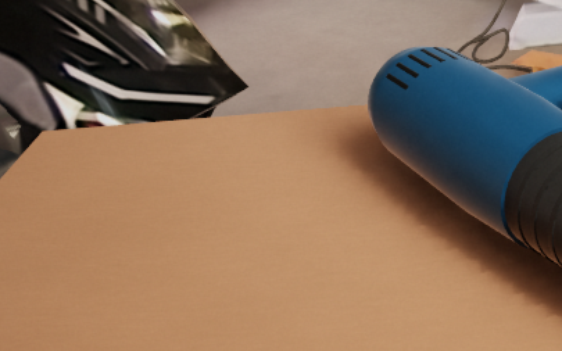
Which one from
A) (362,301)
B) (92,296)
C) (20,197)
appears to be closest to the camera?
(362,301)

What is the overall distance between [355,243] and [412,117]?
0.071 metres

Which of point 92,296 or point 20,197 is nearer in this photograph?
point 92,296

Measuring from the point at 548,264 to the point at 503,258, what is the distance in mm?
22

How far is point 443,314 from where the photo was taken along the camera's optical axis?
0.412 metres

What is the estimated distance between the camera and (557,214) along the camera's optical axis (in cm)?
38.1

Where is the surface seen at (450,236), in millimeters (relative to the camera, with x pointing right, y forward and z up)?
(85, 465, -31)

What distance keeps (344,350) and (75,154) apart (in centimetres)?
29.5

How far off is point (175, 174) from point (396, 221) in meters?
0.158

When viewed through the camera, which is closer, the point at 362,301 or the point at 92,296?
the point at 362,301

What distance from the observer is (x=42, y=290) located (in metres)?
0.488

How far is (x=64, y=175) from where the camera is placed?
1.987 ft

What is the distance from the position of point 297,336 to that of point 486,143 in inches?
4.81

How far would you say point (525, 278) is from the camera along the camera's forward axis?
0.424 meters

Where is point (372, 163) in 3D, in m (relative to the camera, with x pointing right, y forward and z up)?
(0.054, 0.549, 0.007)

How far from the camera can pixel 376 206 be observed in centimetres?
50.4

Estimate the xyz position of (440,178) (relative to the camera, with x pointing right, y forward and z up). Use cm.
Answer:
(7.9, 45.6, -0.1)

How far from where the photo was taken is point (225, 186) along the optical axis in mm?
554

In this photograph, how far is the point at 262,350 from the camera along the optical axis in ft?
1.353

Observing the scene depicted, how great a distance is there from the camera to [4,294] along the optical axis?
491 millimetres

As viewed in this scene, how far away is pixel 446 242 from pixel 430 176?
3.4 centimetres

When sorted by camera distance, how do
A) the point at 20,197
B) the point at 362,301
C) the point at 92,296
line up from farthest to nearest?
the point at 20,197
the point at 92,296
the point at 362,301
